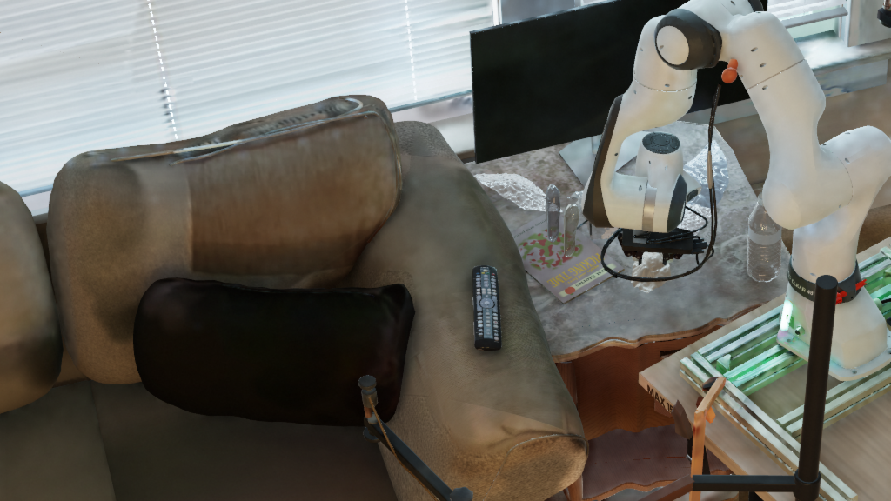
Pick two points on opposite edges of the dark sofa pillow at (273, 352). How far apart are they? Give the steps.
Physical size ≈ 50.8 cm
Edges: (133, 348), (405, 356)
Size in the image = sqrt((405 - 133)^2 + (356 - 348)^2) = 272 px
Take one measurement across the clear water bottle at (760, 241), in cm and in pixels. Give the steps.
Physical size ≈ 6.6 cm
Edges: (747, 241), (782, 242)
Size in the image = sqrt((782 - 747)^2 + (242 - 241)^2) = 35 px
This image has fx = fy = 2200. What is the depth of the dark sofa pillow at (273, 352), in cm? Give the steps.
Depth = focal length * physical size / size in the image = 2200 * 50.8 / 272 = 410.9 cm
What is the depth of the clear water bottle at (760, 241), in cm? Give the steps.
Depth = focal length * physical size / size in the image = 2200 * 6.6 / 35 = 414.9 cm
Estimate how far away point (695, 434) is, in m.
3.764
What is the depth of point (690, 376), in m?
3.849
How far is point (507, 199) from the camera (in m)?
4.504
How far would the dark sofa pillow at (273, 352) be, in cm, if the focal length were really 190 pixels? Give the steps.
Depth = focal length * physical size / size in the image = 190 * 50.8 / 272 = 35.5 cm
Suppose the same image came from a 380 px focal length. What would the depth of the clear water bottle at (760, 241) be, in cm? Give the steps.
Depth = focal length * physical size / size in the image = 380 * 6.6 / 35 = 71.7 cm
